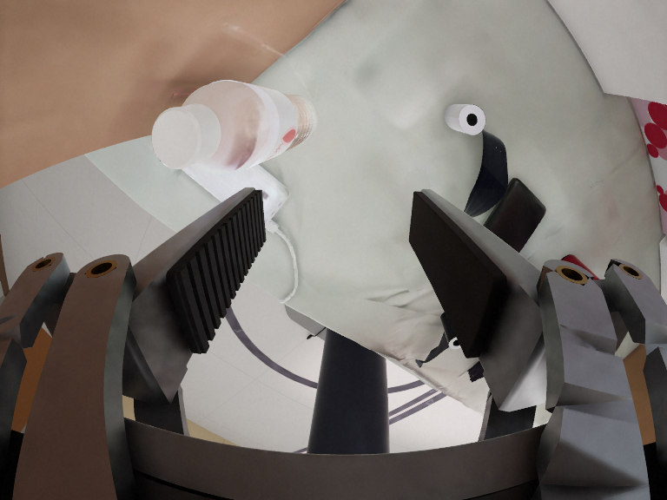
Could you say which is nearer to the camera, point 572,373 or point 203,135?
point 572,373

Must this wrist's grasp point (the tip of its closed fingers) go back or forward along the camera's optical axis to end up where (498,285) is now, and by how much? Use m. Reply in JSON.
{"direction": "back", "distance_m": 0.065}

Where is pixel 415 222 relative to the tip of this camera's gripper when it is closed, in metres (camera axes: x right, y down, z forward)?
(0.027, 0.005, -0.011)

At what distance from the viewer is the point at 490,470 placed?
0.053 ft

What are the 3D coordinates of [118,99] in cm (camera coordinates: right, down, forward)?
(-13.3, -9.3, 12.7)

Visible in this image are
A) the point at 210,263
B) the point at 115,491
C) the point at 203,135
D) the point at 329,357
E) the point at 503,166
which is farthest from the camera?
the point at 329,357

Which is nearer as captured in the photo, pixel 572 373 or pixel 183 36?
pixel 572 373

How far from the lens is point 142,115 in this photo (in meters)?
0.169

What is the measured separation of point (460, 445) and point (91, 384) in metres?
0.032

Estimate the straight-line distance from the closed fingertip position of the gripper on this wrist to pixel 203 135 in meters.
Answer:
0.071

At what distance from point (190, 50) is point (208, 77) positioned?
6.3cm

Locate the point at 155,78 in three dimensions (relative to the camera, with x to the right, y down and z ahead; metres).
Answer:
(-0.118, -0.114, 0.143)

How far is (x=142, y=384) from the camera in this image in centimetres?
3.9

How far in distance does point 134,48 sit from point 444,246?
17.1 centimetres

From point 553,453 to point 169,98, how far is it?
26.2cm

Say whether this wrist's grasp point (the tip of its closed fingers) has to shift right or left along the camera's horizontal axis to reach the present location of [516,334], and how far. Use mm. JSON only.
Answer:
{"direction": "right", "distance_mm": 29}

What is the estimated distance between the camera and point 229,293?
0.233ft

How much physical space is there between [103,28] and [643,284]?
0.620 feet

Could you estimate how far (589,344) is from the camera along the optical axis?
0.022 meters

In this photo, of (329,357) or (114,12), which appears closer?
(114,12)

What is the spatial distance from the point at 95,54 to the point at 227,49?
0.125 metres

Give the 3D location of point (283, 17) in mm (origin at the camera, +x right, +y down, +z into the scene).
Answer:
(-42, -196, 187)

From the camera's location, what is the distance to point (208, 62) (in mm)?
178

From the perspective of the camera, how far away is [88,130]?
0.400 ft

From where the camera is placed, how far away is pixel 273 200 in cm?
35.0

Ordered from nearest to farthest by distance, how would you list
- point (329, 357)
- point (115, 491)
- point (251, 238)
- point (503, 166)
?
point (115, 491), point (251, 238), point (503, 166), point (329, 357)

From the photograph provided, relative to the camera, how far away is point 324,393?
1.966 ft
